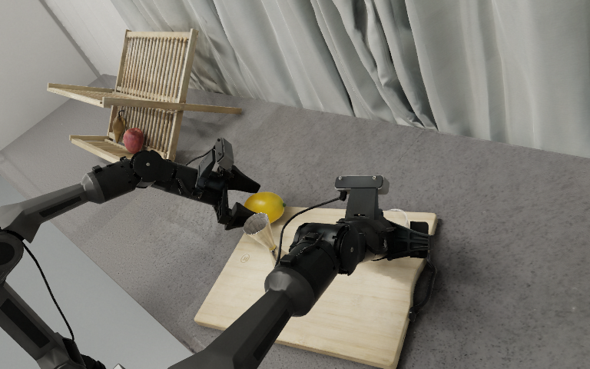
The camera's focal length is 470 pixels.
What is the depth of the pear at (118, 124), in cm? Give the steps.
Real span ≈ 9.7 cm
Endpoints: (118, 111), (118, 141)
Span in the image = 141 − 111 = 30 px
Depth = focal length × real span ÷ span in the image = 470 × 9.7 ÷ 30 = 152.0 cm
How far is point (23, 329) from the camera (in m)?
0.772
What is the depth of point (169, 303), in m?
0.919
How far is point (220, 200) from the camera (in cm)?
86.5
